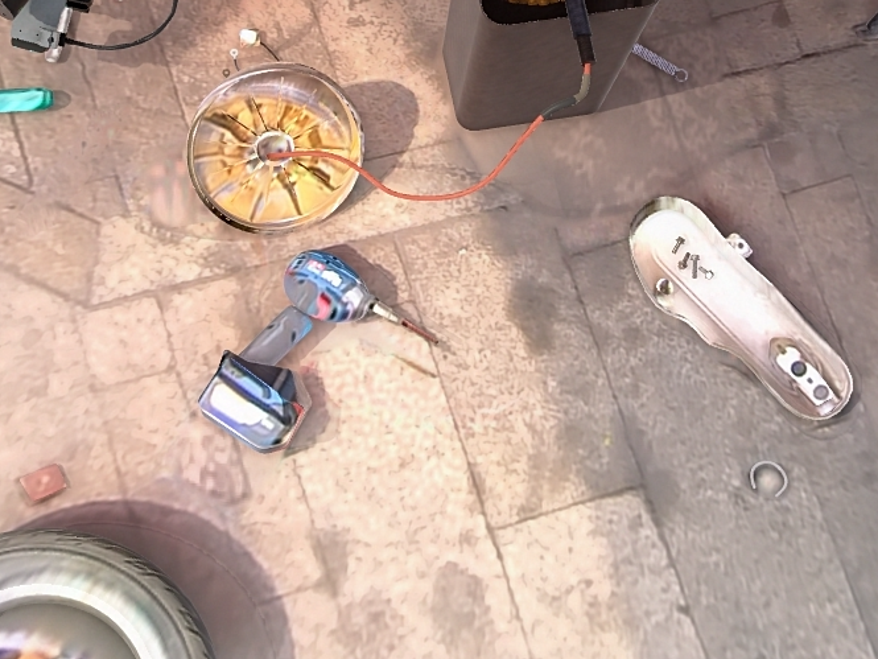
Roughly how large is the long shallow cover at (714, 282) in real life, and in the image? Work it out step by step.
Physical span ≈ 35.3 cm
Endpoints: (632, 218), (851, 390)
Apparent span = √((851 − 632)² + (390 − 218)²) = 278 px
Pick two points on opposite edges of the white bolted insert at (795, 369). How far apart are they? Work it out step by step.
Physical span ≈ 10.3 cm
Endpoints: (772, 338), (821, 404)
Apparent span = √((821 − 772)² + (404 − 338)²) = 82 px
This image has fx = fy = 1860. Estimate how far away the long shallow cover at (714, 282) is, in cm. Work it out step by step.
Distance from the camera = focal length × physical span ÷ apparent span = 1860 × 35.3 ÷ 278 = 236.2 cm
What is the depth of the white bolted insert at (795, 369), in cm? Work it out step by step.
Distance from the camera = focal length × physical span ÷ apparent span = 1860 × 10.3 ÷ 82 = 233.6 cm
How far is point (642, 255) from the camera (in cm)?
236.3
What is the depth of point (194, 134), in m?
2.216
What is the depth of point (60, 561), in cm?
208.4
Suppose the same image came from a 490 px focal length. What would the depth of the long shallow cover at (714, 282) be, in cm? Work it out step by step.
Distance from the camera = focal length × physical span ÷ apparent span = 490 × 35.3 ÷ 278 = 62.2 cm
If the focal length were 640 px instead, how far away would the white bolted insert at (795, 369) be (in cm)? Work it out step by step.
Distance from the camera = focal length × physical span ÷ apparent span = 640 × 10.3 ÷ 82 = 80.4 cm
